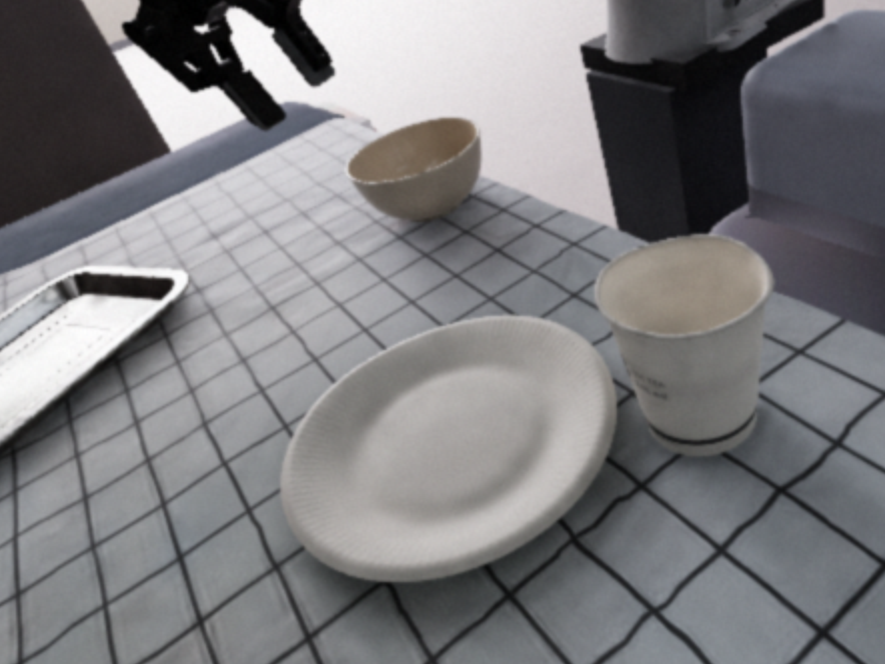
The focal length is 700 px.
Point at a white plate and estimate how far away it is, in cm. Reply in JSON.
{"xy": [499, 409], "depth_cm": 37.9}
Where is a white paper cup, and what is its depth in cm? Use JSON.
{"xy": [695, 387], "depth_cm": 29.4}
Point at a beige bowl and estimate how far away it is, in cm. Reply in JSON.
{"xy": [423, 163], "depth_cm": 63.8}
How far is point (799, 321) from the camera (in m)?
0.383
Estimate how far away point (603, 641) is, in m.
0.268
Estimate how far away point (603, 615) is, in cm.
27.7
